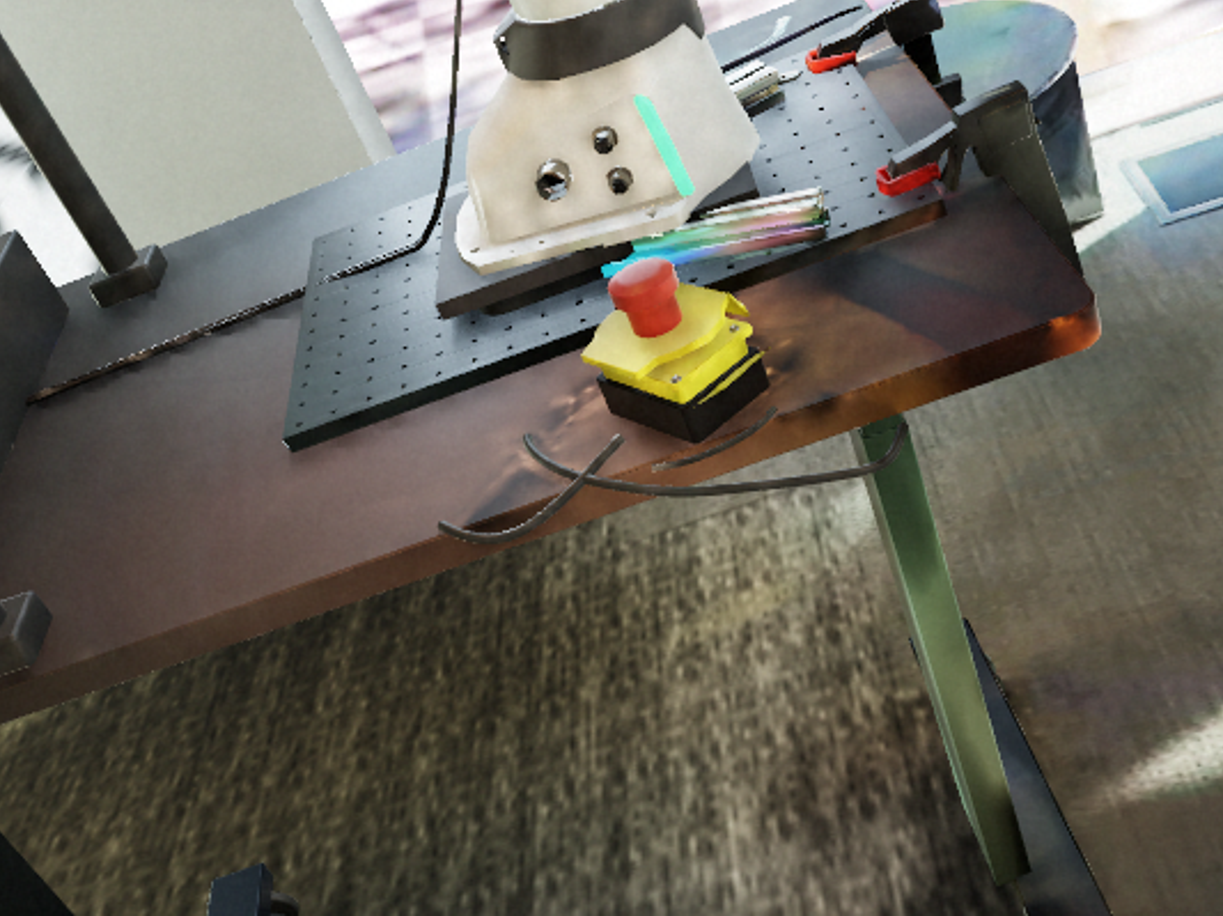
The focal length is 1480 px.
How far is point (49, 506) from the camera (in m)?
1.055
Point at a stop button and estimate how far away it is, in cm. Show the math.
Location: (675, 386)
Opposite edges: (601, 322), (768, 387)
Apparent size = sqrt((768 - 601)^2 + (387 - 322)^2) = 179 px
Actual size ≈ 10.4 cm
Depth = focal length * actual size / apparent size = 1480 * 10.4 / 179 = 86.0 cm
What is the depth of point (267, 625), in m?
0.879
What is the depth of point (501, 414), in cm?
93.4
